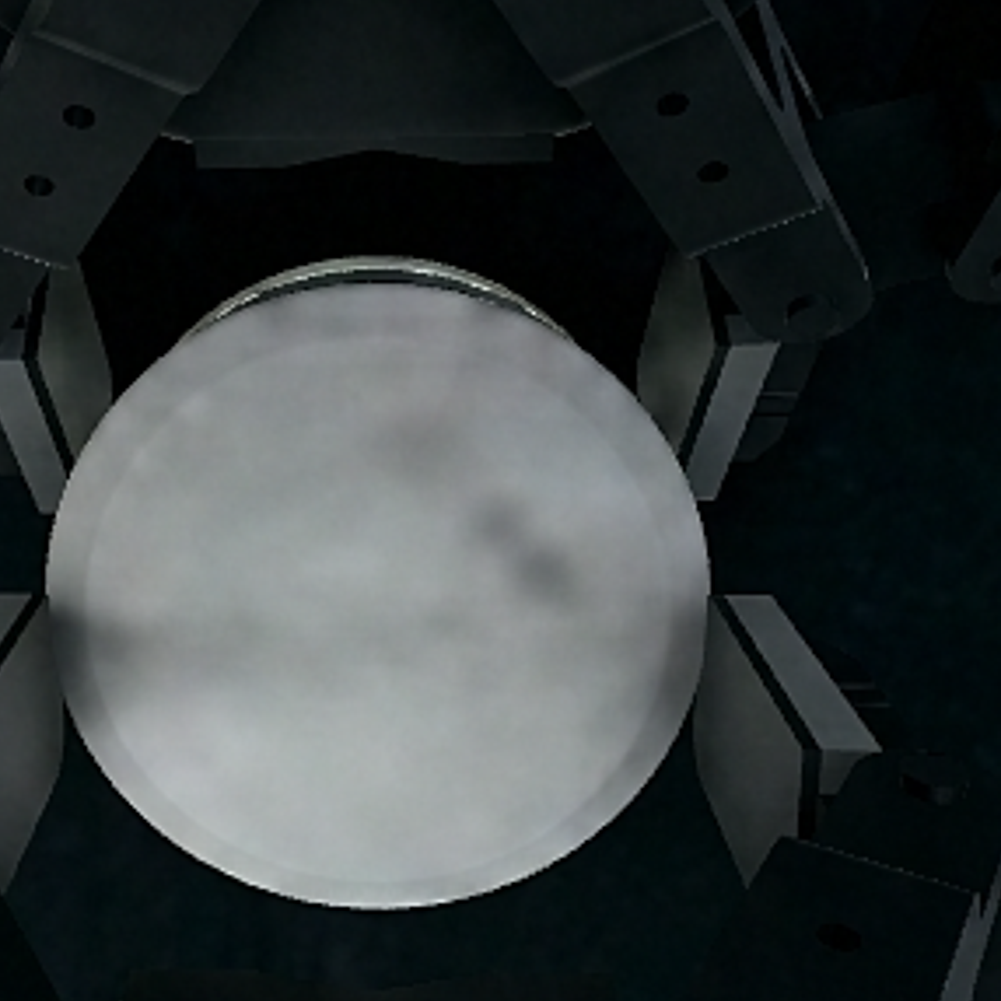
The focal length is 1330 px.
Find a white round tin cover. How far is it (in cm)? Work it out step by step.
Location: (330, 715)
Opposite edges: (49, 596), (706, 596)
Size in the image = 706 - 49 = 657 px
Physical size ~ 7.2 cm
Distance from the camera = focal length * physical size / size in the image = 1330 * 7.2 / 657 = 14.6 cm
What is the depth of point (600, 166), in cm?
17.7
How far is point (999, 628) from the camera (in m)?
0.191
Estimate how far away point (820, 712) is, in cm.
11.8
